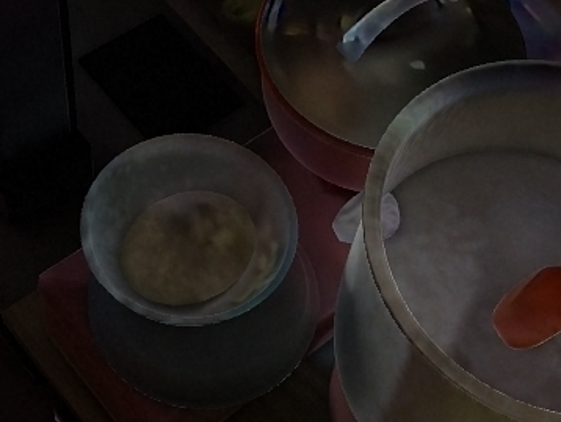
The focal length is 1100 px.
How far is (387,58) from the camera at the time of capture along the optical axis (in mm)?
1104

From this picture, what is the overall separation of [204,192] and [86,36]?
1.891 feet

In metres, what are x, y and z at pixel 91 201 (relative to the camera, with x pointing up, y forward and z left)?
(0.009, 1.067, 0.181)

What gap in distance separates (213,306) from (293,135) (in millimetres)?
198

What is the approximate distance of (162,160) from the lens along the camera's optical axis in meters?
1.127

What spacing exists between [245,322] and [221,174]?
0.504ft

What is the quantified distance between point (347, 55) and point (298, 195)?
0.194m

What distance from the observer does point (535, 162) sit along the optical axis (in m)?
1.076

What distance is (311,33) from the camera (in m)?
1.121

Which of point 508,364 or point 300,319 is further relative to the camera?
point 300,319

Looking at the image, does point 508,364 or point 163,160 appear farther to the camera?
point 163,160

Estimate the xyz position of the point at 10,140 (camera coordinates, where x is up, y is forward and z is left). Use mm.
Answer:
(85, 1340, 325)

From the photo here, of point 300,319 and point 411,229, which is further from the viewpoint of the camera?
point 300,319

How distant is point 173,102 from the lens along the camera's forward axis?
156.9 cm

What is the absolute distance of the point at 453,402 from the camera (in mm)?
875

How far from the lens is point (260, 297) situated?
1036 millimetres

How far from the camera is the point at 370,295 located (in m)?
0.915
